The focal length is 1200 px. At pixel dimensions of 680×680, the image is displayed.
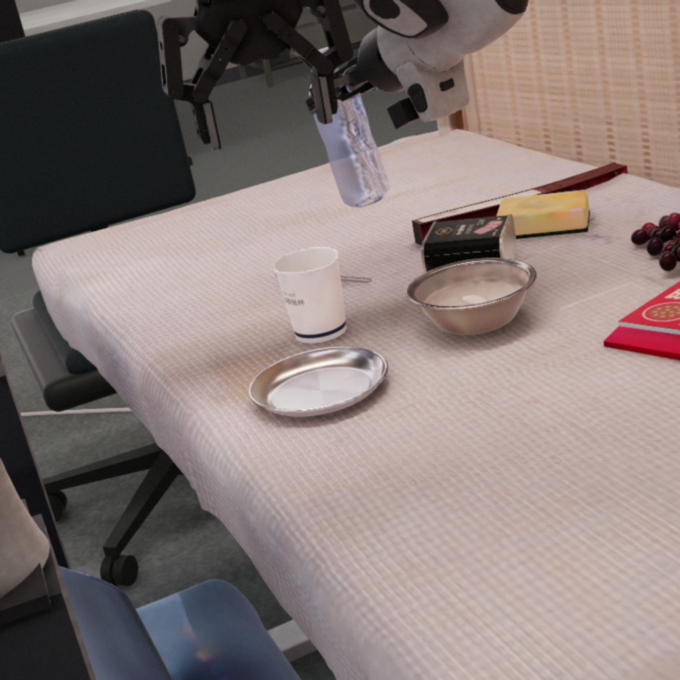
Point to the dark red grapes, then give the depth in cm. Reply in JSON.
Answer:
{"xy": [664, 235], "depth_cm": 131.9}

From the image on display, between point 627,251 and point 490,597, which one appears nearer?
point 490,597

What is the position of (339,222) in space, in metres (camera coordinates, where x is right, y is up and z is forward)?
(-0.001, 0.163, 1.665)

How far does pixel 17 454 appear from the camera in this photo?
4.632 ft

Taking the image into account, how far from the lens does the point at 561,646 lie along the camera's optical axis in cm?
76.1

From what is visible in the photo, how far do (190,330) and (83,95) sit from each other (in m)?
1.239

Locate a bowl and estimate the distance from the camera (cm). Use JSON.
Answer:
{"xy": [467, 317], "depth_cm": 120.0}

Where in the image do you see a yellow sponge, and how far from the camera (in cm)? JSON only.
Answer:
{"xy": [537, 213], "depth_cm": 144.7}

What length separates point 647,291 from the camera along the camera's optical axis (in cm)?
124.8

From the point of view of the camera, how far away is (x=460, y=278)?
1299mm

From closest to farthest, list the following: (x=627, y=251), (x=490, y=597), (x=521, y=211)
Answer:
(x=490, y=597), (x=627, y=251), (x=521, y=211)

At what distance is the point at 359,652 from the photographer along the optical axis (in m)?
0.836

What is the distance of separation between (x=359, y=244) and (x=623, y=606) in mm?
847

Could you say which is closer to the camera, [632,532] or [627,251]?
[632,532]

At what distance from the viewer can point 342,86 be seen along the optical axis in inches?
53.99

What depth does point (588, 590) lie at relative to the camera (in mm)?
809

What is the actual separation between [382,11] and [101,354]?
602 mm

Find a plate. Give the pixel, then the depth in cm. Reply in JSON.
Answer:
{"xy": [284, 394], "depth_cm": 117.9}

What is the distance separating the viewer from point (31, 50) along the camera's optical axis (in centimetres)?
240.6

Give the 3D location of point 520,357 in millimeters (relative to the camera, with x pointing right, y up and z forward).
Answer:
(174, -17, 1161)

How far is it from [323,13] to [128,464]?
1.744 metres

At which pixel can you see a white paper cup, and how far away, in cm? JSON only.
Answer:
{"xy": [305, 297], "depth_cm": 126.3}
